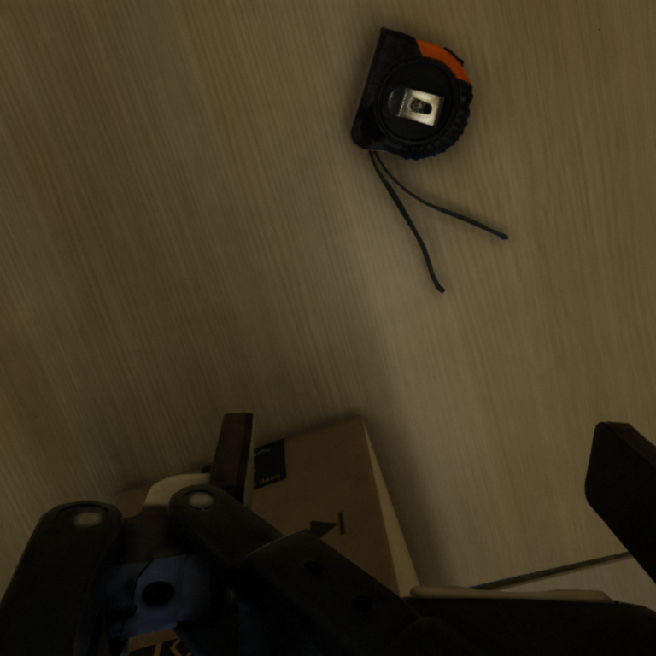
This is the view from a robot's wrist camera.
[request] left/right distance from the fingertips to the point at x=326, y=171
[reply] Left 0.2 cm.
[request] Lining up with the point at x=307, y=156 — what's the left/right and up/down move for the gripper?
A: left 1.6 cm, up 5.9 cm
B: left 1.6 cm, down 5.9 cm
[reply] A
[request] Give the straight-line distance between the point at x=468, y=270 and the tool tip.
A: 15.5 cm
B: 31.4 cm
[reply] B
[request] Determine the axial distance between the fingertips and the point at x=326, y=171.
A: 29.9 cm
B: 17.2 cm
C: 52.0 cm
[reply] A
[request] Along the gripper's pointing direction, would the point at x=307, y=156 lie beyond a 60 cm advance?
A: No
B: Yes
[reply] A
